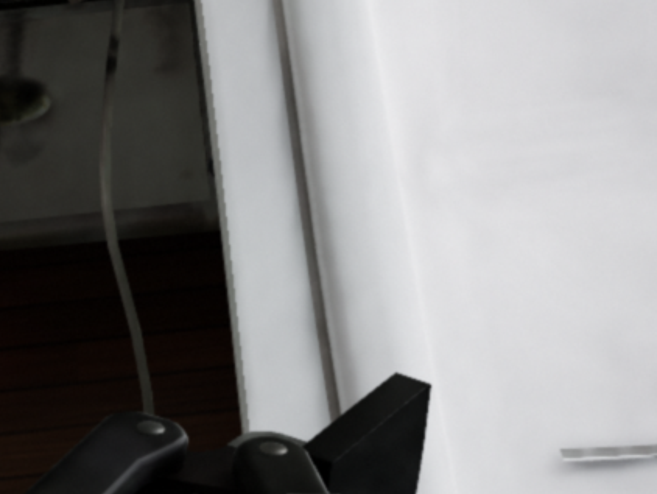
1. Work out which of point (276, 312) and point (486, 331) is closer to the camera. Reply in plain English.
Point (276, 312).
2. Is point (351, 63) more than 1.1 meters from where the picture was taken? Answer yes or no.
Yes.
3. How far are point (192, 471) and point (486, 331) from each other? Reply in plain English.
My estimate is 1.22 meters.
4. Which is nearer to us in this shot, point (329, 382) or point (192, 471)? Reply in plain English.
Point (192, 471) is closest.
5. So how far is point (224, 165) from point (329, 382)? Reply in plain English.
0.17 meters or so.
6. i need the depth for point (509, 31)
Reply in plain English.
Around 1.73 meters.
